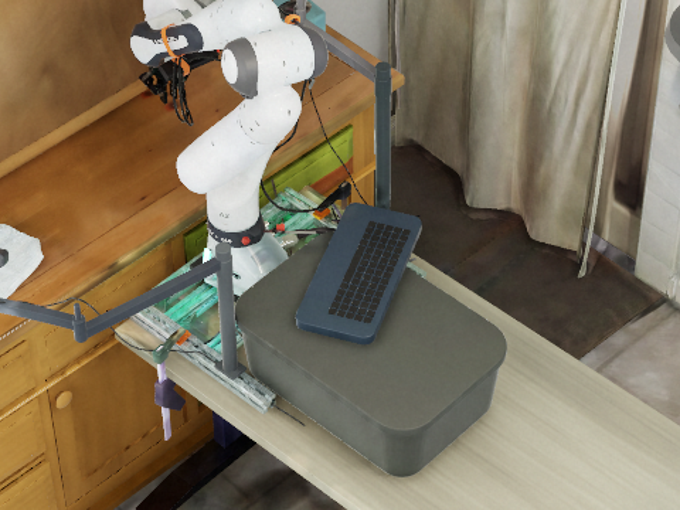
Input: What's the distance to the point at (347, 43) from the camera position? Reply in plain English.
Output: The point at (347, 43) appears at a camera distance of 17.0 ft.
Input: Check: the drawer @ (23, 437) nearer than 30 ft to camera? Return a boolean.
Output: True
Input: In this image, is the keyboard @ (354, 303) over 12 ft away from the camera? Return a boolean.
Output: True
